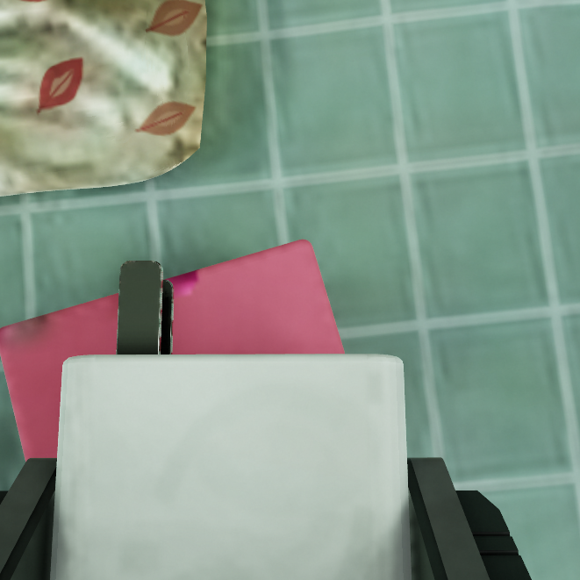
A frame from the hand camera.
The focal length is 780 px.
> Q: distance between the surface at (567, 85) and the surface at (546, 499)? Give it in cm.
12.5 centimeters.
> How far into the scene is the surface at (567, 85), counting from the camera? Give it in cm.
24.2 centimeters.
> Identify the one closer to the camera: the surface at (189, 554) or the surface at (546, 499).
The surface at (189, 554).
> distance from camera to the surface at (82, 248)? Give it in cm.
24.0 centimeters.
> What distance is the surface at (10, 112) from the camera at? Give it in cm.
21.6 centimeters.
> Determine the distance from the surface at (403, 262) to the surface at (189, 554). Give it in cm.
14.7 centimeters.
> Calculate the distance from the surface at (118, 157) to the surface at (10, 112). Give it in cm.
3.1 centimeters.
